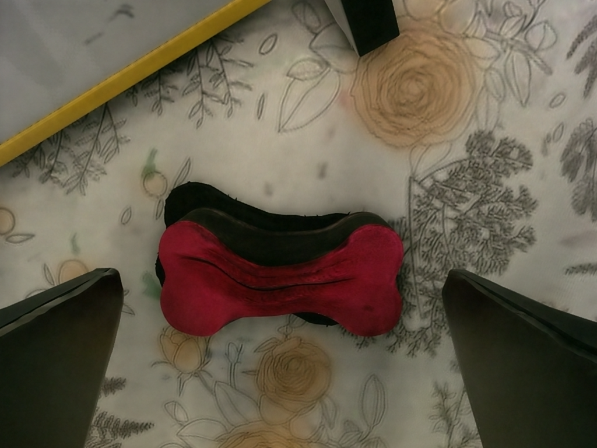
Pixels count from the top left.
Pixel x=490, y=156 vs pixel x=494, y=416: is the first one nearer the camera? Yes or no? no
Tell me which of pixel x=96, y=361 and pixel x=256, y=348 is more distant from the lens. pixel x=256, y=348
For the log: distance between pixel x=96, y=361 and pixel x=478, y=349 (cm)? 9.1
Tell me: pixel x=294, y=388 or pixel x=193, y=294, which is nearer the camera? pixel x=193, y=294
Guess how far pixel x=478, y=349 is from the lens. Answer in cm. 12.7
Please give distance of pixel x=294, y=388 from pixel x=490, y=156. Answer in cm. 10.4
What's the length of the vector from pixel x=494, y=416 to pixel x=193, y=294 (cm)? 8.9
